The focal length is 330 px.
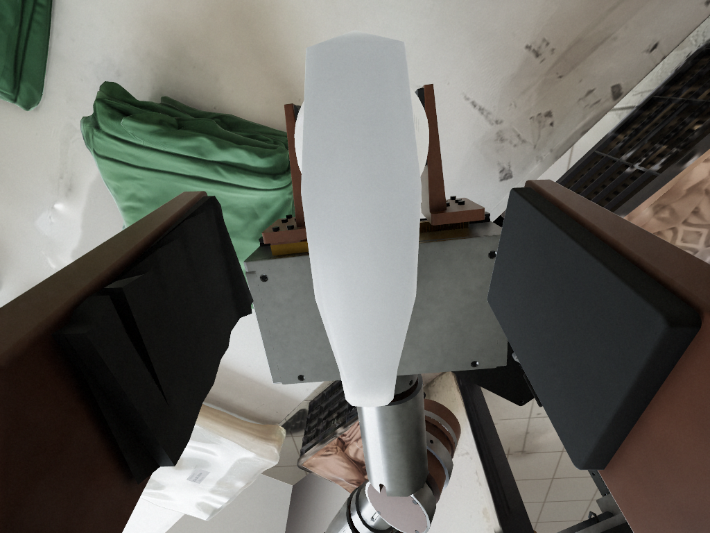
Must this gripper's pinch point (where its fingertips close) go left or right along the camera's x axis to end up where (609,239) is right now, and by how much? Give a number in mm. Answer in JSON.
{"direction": "right", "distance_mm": 28}

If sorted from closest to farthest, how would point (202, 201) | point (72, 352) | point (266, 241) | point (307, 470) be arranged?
point (72, 352)
point (202, 201)
point (266, 241)
point (307, 470)

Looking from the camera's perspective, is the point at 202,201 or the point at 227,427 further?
the point at 227,427

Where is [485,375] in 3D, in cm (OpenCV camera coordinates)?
(40.1, 33.5, 101.1)

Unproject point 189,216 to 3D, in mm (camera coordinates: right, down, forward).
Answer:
(-26, -8, 52)

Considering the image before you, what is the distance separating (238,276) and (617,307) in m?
0.06

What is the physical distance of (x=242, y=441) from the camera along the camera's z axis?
45.0 cm

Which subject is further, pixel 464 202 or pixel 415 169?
pixel 464 202

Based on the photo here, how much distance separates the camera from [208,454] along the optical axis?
1.547 feet

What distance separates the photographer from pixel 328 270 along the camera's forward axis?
65 millimetres

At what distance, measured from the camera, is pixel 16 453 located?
0.089 ft

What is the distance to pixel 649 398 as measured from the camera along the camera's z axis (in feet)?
0.11

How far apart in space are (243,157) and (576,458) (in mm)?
246

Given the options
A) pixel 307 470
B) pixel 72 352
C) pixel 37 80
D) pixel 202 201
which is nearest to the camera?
pixel 72 352

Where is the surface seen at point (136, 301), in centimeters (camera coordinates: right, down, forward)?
(-2.5, 0.4, 3.8)

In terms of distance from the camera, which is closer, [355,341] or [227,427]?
[355,341]

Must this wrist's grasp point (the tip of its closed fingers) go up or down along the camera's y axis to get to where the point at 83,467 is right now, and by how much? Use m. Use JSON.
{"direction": "down", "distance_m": 0.023}

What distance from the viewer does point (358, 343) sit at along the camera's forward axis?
0.244ft

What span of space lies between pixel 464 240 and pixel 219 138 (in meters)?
0.18

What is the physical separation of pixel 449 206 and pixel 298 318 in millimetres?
107

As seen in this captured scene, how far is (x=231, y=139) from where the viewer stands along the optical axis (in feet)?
0.77

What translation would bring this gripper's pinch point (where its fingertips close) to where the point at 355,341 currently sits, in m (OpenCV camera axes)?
(-0.002, 0.020, 0.008)

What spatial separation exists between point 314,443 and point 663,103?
1.71 metres

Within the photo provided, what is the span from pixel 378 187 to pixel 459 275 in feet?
0.44

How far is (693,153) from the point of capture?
743mm

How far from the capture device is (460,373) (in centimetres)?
100.6

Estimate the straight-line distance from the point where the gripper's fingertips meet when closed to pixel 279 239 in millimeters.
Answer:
120
